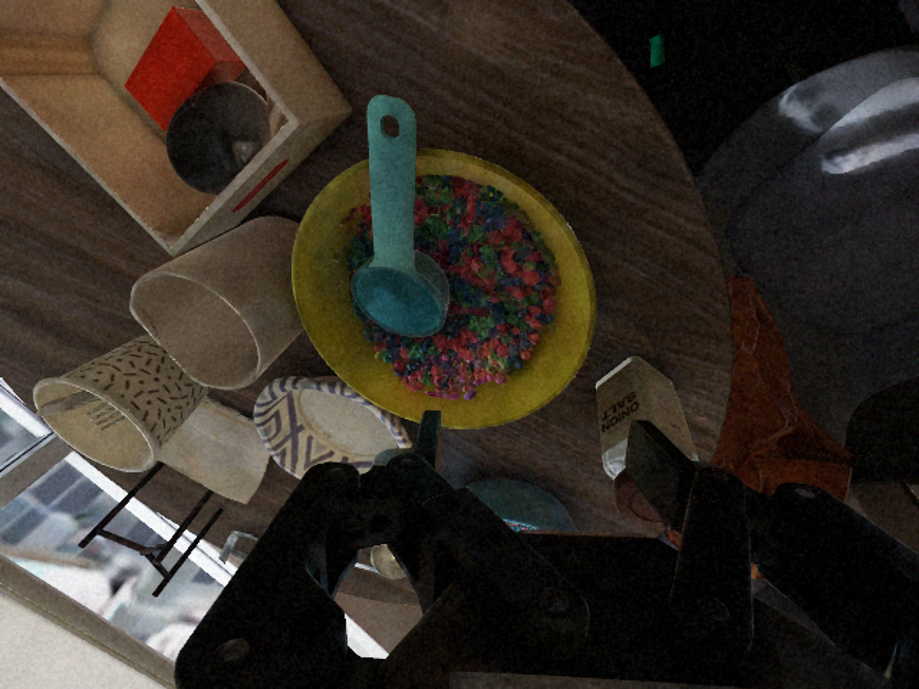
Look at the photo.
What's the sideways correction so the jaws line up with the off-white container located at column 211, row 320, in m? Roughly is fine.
Best guess: 0.20 meters left.

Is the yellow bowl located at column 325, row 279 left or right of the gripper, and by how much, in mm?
Maybe 114 millimeters left.

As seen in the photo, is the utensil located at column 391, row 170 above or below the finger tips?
In the photo, the utensil located at column 391, row 170 is above the finger tips.

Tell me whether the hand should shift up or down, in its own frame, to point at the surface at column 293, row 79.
Go up.

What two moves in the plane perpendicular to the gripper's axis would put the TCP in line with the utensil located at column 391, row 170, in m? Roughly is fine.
Go 0.06 meters left and 0.10 meters up.

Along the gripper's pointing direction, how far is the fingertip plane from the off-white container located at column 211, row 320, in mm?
Approximately 123 millimeters.

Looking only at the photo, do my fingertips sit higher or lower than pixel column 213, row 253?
In the photo, the fingertips appear lower than pixel column 213, row 253.

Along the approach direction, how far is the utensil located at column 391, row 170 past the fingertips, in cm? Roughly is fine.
It's 5 centimeters.

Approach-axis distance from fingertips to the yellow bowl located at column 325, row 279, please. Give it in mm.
The yellow bowl located at column 325, row 279 is 106 millimeters ahead.

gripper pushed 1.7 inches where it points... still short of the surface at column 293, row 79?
yes

